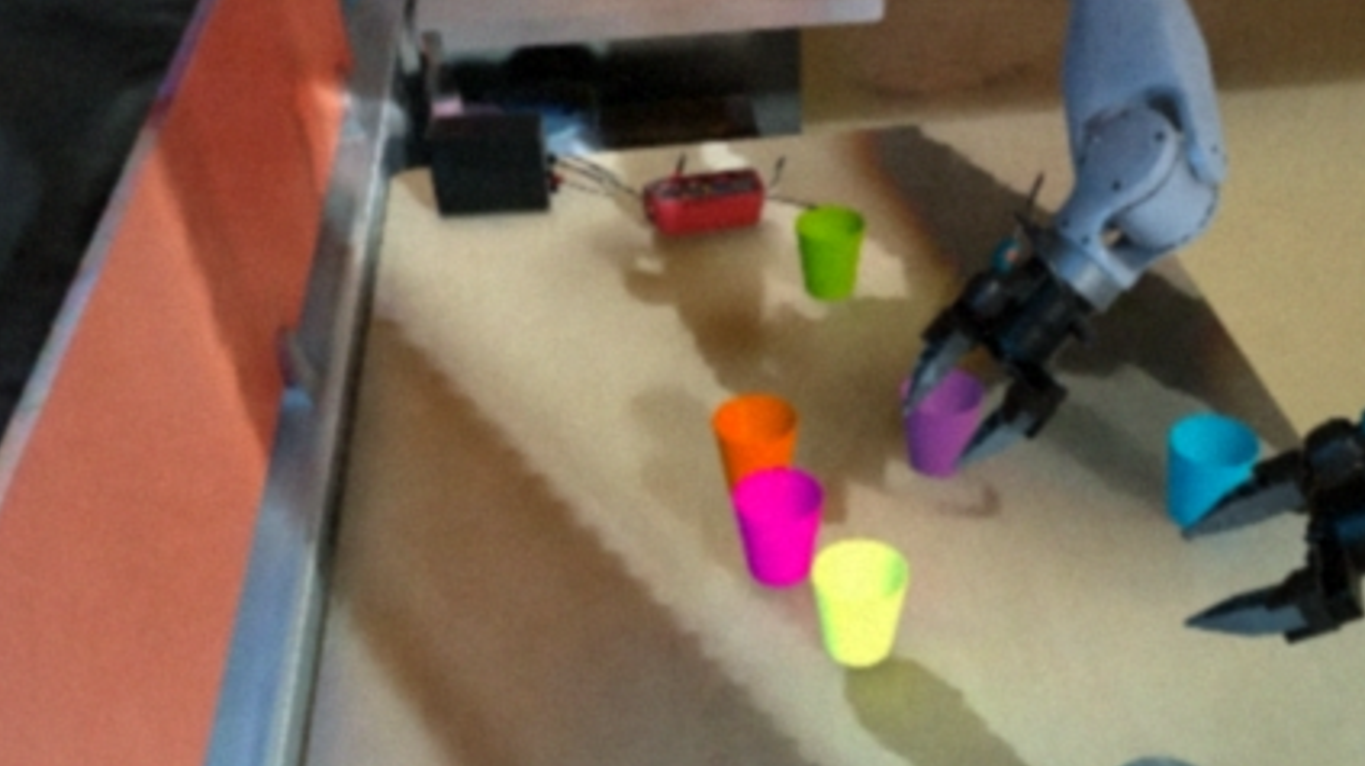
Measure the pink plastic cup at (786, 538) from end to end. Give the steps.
True size ≈ 10.0 cm
Edges: (771, 470), (797, 582)
Size in the image = √((797 − 771)² + (582 − 470)²) = 115 px
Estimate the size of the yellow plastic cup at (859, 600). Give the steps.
True size ≈ 10.2 cm
Edges: (859, 540), (859, 666)
Size in the image = 666 − 540 = 126 px
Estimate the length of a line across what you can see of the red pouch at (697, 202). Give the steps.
True size ≈ 14.8 cm
Edges: (644, 209), (765, 194)
Size in the image = √((765 − 644)² + (209 − 194)²) = 122 px
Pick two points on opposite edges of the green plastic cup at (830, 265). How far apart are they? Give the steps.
True size ≈ 10.6 cm
Edges: (830, 205), (830, 299)
Size in the image = 299 − 205 = 94 px
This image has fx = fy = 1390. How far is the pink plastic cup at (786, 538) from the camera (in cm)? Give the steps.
Depth = focal length × true size ÷ size in the image = 1390 × 10.0 ÷ 115 = 120.9 cm
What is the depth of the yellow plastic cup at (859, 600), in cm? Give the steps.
Depth = focal length × true size ÷ size in the image = 1390 × 10.2 ÷ 126 = 112.5 cm
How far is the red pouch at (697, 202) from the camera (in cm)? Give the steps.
Depth = focal length × true size ÷ size in the image = 1390 × 14.8 ÷ 122 = 168.6 cm
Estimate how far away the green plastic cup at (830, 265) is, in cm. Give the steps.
Depth = focal length × true size ÷ size in the image = 1390 × 10.6 ÷ 94 = 156.7 cm
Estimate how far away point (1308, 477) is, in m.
0.895
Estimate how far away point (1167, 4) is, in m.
1.050
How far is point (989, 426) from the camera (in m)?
1.081
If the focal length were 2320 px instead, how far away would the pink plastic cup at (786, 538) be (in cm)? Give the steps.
Depth = focal length × true size ÷ size in the image = 2320 × 10.0 ÷ 115 = 201.7 cm
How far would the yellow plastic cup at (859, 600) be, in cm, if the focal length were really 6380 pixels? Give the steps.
Depth = focal length × true size ÷ size in the image = 6380 × 10.2 ÷ 126 = 516.5 cm
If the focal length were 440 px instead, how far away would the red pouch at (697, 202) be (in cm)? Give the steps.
Depth = focal length × true size ÷ size in the image = 440 × 14.8 ÷ 122 = 53.4 cm
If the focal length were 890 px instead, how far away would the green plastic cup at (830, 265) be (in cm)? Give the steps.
Depth = focal length × true size ÷ size in the image = 890 × 10.6 ÷ 94 = 100.4 cm
